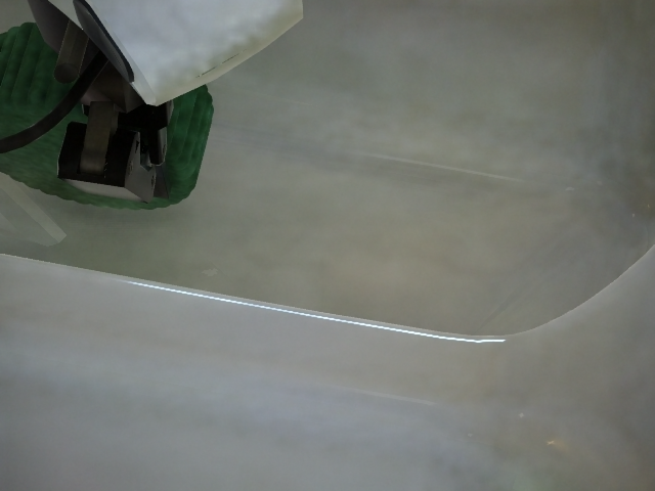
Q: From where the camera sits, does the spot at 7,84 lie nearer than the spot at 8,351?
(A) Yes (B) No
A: B
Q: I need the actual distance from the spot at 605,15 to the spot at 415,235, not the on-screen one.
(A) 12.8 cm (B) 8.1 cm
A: A
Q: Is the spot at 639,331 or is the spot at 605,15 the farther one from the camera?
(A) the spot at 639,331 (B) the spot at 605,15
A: B
